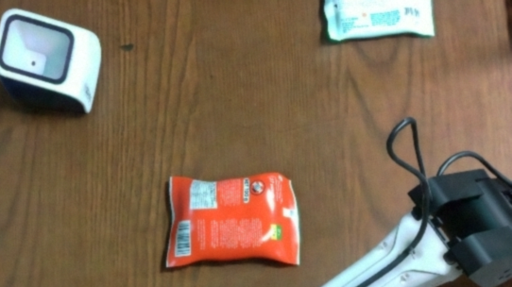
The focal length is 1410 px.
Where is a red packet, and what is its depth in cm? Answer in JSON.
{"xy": [235, 208], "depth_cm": 160.9}
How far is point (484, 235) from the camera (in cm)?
119.1
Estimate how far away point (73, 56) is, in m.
1.65
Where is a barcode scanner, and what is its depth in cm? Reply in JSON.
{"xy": [58, 59], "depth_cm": 165.6}
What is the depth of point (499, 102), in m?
1.67
